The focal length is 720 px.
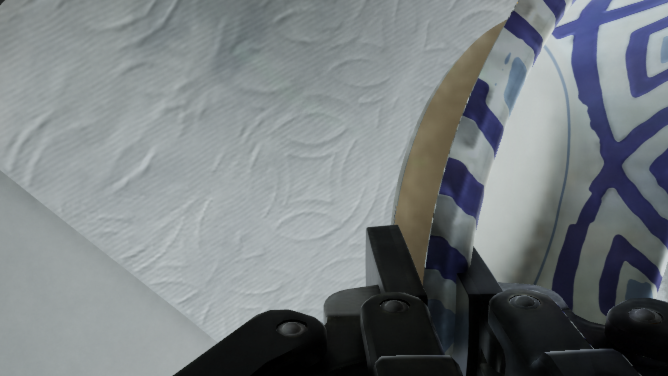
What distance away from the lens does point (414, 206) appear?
0.168 metres

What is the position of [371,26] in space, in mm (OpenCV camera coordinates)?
(13, -58, 260)

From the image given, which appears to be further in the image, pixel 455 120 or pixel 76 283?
pixel 76 283

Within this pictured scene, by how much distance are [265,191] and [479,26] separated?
0.106m

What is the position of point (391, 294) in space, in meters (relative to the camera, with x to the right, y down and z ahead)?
(0.010, 0.019, 0.128)

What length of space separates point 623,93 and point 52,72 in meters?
0.178

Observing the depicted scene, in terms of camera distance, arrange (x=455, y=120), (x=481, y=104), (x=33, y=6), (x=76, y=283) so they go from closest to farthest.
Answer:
1. (x=481, y=104)
2. (x=455, y=120)
3. (x=33, y=6)
4. (x=76, y=283)

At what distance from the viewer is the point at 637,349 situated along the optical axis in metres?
0.118

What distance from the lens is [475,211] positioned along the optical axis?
142 mm

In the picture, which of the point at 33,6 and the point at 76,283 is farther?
the point at 76,283

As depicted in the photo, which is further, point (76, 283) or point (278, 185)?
point (278, 185)

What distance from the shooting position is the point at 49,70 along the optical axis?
0.686 ft

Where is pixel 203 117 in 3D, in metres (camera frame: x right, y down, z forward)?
(-0.044, -0.023, 0.238)

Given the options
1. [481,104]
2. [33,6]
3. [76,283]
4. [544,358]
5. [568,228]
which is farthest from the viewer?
[568,228]

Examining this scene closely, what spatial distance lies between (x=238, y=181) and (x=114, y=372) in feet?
0.260

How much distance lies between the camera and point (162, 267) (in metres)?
0.242

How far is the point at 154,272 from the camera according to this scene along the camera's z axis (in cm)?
24.1

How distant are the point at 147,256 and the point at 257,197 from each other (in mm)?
44

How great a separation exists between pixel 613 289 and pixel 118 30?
0.182 metres

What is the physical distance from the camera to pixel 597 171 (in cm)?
25.0

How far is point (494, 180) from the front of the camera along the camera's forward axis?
222mm

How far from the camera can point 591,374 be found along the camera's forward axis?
98 millimetres

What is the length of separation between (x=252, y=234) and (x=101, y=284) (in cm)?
5.5
